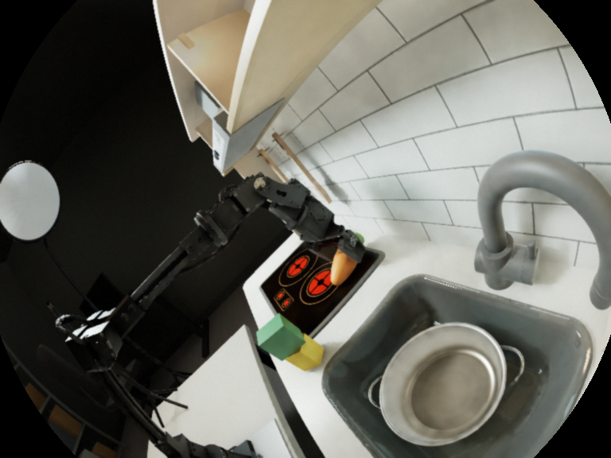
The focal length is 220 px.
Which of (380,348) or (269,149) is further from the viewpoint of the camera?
(269,149)

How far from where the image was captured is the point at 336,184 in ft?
1.18

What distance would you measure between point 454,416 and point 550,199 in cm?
21.3

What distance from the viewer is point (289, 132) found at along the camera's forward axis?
1.104 feet

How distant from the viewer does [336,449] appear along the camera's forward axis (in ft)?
0.43

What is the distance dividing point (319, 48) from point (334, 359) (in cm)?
30.5

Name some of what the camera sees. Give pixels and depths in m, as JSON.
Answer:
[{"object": "tap lever", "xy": [530, 258], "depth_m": 0.111}, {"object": "metal pot", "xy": [441, 387], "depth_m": 0.163}, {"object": "tap spout", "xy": [496, 181], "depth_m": 0.094}, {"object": "wooden spoon", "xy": [326, 197], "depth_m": 0.364}, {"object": "yellow block", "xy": [305, 359], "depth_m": 0.228}, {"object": "green block", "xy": [285, 335], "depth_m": 0.218}]

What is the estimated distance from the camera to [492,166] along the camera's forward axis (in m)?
0.10

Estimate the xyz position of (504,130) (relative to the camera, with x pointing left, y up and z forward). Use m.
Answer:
(-0.138, 0.068, 0.099)

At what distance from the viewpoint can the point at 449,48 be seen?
88 mm

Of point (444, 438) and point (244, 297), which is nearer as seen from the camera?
point (444, 438)

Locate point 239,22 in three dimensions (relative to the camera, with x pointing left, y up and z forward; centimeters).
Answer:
(7.6, 23.9, 17.1)

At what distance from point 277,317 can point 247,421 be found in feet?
1.13

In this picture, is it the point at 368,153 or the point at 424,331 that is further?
the point at 368,153

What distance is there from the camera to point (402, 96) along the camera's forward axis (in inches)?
5.87

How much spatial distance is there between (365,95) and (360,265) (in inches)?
9.48

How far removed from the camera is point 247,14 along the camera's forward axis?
6.76 inches

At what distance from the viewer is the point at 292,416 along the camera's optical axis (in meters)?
0.71
